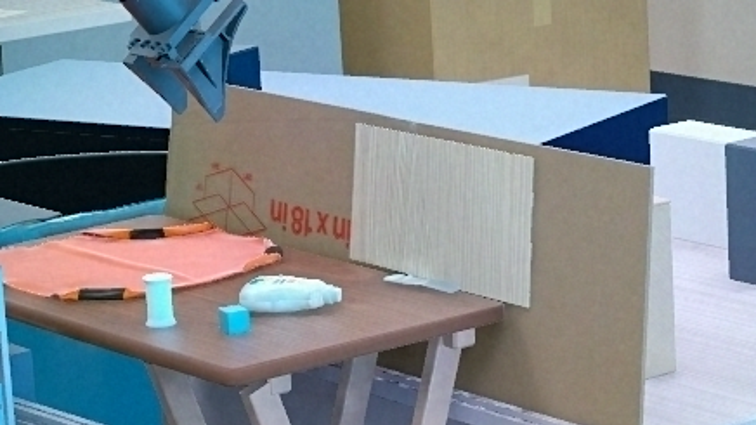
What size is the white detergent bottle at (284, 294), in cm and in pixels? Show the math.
True size ≈ 10.2 cm
Opposite edges: (239, 294), (341, 294)
Size in the image = 341 - 239 = 102 px
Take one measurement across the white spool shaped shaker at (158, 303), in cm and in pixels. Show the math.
True size ≈ 5.3 cm
Opposite edges: (156, 274), (160, 327)
Size in the image = √((160 - 156)² + (327 - 274)²) = 53 px
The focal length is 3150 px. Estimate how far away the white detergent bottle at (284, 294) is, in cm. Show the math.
Distance from the camera = focal length × true size / size in the image = 3150 × 10.2 / 102 = 315.0 cm
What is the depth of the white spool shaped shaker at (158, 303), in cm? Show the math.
Distance from the camera = focal length × true size / size in the image = 3150 × 5.3 / 53 = 315.0 cm
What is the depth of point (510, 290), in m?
3.128
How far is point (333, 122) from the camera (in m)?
3.346
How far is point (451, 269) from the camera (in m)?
3.201
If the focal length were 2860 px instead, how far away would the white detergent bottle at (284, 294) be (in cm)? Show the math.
Distance from the camera = focal length × true size / size in the image = 2860 × 10.2 / 102 = 286.0 cm
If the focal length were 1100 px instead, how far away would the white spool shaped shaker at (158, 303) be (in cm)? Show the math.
Distance from the camera = focal length × true size / size in the image = 1100 × 5.3 / 53 = 110.0 cm
